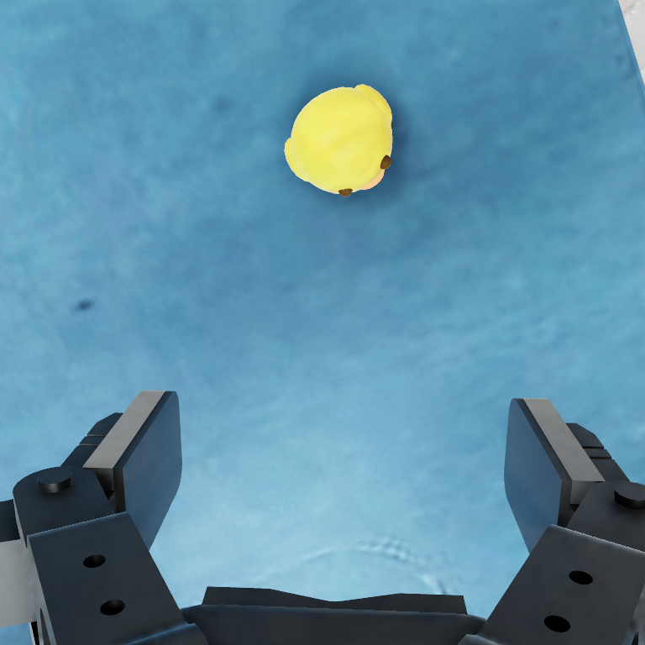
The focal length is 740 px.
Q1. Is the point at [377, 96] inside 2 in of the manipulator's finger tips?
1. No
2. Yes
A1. 1. No

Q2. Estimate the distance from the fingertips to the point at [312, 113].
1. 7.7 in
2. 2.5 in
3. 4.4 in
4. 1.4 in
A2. 3. 4.4 in

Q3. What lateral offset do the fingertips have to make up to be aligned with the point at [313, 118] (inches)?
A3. Left 0.4 in

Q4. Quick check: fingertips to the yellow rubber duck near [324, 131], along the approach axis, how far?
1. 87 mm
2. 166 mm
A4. 1. 87 mm

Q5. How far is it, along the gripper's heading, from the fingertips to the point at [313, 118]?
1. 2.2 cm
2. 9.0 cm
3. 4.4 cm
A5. 2. 9.0 cm

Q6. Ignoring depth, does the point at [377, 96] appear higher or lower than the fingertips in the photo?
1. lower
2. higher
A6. 2. higher

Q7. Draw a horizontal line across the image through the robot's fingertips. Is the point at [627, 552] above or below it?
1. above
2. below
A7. 2. below

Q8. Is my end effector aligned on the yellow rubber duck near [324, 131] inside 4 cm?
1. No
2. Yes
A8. 1. No

